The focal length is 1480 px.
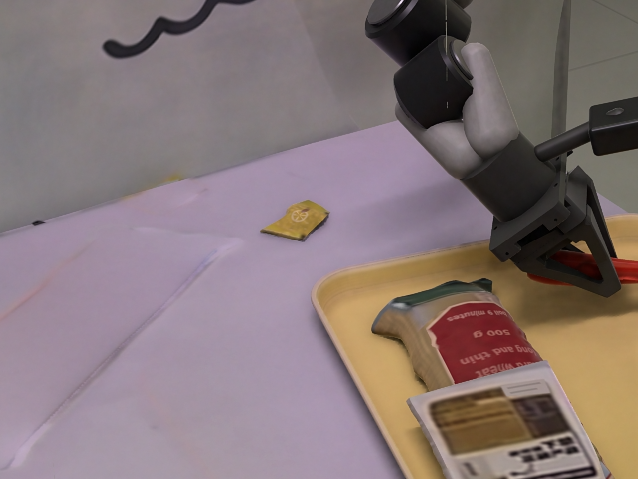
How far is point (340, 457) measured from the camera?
1002mm

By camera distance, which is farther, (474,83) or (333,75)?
(333,75)

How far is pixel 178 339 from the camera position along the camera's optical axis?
113.2cm

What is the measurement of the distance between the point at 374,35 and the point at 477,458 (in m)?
0.340

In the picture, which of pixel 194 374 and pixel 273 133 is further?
pixel 273 133

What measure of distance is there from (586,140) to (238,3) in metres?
0.354

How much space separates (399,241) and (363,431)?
25.7 centimetres

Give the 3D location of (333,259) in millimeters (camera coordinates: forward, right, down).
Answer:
(1222, 12, 17)

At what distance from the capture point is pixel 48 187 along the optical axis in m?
1.286

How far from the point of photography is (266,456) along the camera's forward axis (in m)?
1.007

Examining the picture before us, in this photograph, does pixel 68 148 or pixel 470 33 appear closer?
pixel 68 148

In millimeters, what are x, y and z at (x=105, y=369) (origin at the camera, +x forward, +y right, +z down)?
(1103, -159, 97)

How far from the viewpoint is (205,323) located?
114.9 cm

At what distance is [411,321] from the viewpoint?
1091 millimetres

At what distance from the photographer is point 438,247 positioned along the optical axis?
1231 mm

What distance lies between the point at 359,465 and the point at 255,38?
0.450 metres

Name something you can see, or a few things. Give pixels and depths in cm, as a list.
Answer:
- yellow candy (306, 220): 126.6 cm

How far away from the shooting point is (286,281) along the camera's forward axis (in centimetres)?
119.6
